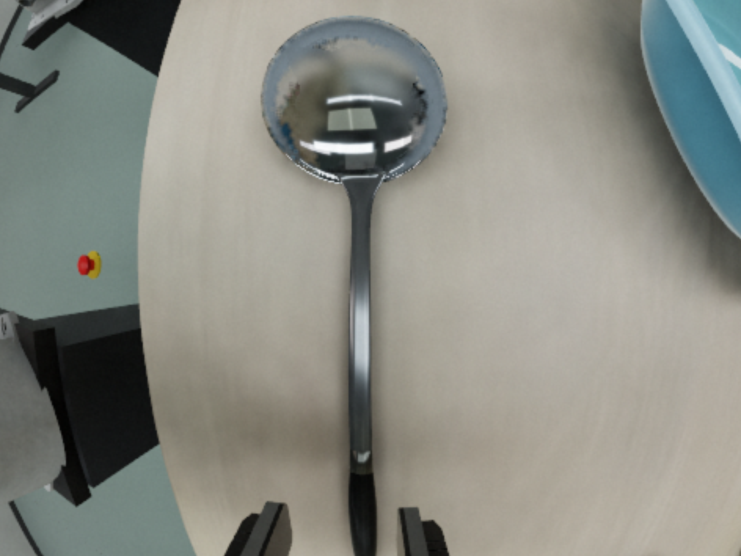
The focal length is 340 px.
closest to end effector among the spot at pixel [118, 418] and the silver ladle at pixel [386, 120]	The silver ladle.
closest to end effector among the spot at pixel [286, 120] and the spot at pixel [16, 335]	The spot at pixel [286, 120].
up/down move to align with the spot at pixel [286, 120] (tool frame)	Up 0.154 m.
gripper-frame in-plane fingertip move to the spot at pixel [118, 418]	Left 0.241 m and down 0.051 m.
